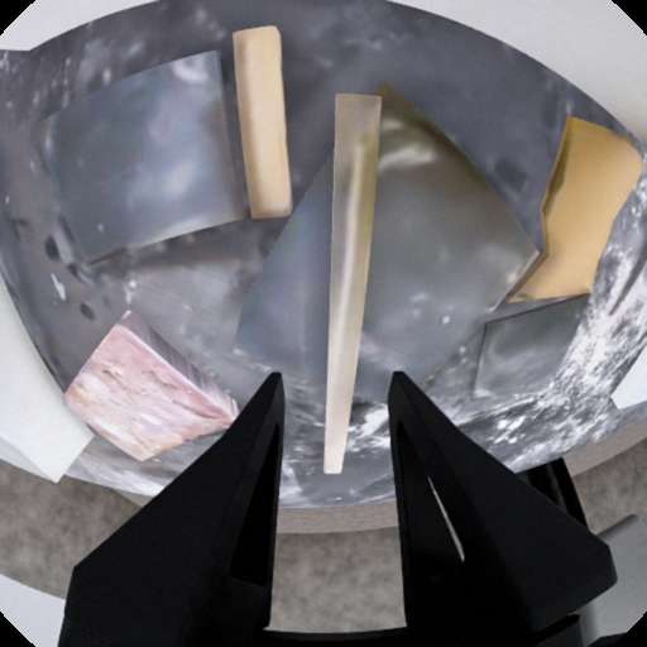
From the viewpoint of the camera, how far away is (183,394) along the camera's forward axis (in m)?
0.109

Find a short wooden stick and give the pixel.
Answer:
(271, 197)

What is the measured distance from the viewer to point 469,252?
0.076m

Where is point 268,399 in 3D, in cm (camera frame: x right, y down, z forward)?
(-1.4, 1.9, 7.1)

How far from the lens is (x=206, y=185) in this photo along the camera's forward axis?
2.59 inches

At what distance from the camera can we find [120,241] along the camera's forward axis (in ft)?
0.243

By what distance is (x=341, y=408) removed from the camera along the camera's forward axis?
0.350 feet

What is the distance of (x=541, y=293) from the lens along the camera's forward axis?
0.272ft

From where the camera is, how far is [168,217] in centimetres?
7.1

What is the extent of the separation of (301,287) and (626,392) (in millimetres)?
208

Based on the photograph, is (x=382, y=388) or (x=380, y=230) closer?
(x=380, y=230)

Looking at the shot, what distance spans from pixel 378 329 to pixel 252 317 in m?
0.040

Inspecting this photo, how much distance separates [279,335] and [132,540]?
74 millimetres

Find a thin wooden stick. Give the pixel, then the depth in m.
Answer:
(350, 301), 0.078 m

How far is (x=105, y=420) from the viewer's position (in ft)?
0.426

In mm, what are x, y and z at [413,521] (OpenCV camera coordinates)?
(25, 55, 67)

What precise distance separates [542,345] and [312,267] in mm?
97

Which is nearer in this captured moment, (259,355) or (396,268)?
(396,268)

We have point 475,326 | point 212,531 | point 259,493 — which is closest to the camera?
point 212,531

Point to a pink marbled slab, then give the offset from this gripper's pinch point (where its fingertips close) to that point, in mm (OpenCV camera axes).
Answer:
[140,403], offset (-88, 17, 23)
